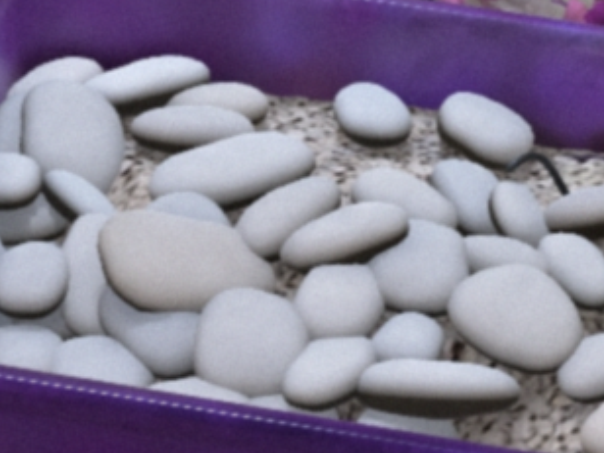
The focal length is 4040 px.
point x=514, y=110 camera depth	108.1 cm.
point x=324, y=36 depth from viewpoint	108.1 cm.
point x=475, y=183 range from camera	101.7 cm.
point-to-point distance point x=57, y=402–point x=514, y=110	23.6 cm.
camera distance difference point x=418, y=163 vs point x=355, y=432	17.2 cm.
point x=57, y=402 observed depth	88.4 cm.
